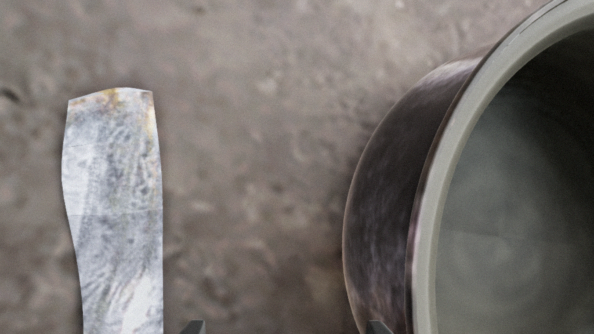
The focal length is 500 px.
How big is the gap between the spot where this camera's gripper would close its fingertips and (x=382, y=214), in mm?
53

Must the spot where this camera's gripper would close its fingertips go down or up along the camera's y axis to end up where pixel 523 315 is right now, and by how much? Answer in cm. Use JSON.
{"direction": "down", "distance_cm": 2.5}

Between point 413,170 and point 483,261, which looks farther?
point 483,261

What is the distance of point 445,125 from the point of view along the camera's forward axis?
4.50 inches

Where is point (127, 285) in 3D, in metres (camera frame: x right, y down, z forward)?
(-0.060, 0.042, 0.178)

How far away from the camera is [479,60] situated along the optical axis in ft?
0.505

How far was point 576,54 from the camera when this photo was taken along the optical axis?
19.2 cm

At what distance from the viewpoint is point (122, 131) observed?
175 mm

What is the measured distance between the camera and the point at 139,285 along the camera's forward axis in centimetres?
17.8

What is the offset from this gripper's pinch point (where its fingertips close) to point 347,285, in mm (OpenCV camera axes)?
(20, 2, 62)

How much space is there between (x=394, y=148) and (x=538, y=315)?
11.8cm

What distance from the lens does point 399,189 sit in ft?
0.467

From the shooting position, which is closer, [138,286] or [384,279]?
[384,279]

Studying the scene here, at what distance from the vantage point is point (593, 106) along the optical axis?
0.213 meters

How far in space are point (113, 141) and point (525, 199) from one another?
0.551ft

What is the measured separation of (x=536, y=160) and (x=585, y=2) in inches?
3.90

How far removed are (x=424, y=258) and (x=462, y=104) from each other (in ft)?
0.120

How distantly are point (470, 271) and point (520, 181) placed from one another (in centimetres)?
4.4

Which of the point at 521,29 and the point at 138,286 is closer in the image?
the point at 521,29

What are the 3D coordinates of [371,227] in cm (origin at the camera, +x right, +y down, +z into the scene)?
(2.3, 1.9, 15.4)

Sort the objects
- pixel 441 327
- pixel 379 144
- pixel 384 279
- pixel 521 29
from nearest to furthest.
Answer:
1. pixel 521 29
2. pixel 384 279
3. pixel 379 144
4. pixel 441 327

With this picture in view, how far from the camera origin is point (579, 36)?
0.558ft

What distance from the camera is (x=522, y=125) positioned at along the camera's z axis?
8.32 inches

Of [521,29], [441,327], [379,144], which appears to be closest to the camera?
[521,29]

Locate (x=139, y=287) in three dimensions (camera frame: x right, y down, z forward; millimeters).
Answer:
(-56, 43, 178)

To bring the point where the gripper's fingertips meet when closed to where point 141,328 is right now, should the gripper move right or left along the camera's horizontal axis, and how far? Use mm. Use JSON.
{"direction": "left", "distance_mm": 53}

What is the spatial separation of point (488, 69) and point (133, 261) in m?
0.133
